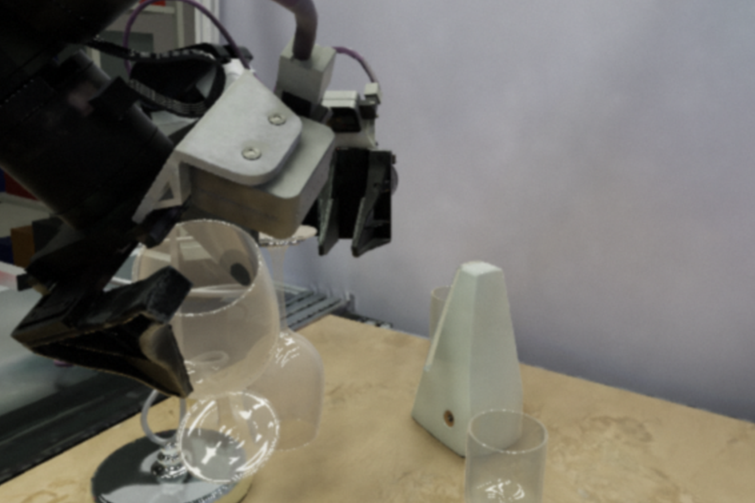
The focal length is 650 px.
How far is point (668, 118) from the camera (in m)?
0.840
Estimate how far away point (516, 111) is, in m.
0.936
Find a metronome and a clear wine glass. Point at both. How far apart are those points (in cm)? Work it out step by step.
Metronome: pixel (467, 359), depth ≈ 68.9 cm
Clear wine glass: pixel (495, 486), depth ≈ 52.5 cm
Offset in the image plane ≈ 6.8 cm
Depth offset = 68.9 - 52.5 = 16.4 cm
Distance = √(offset in the image plane² + depth offset²) = √(6.8² + 16.4²) = 17.8 cm
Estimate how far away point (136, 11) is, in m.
0.784
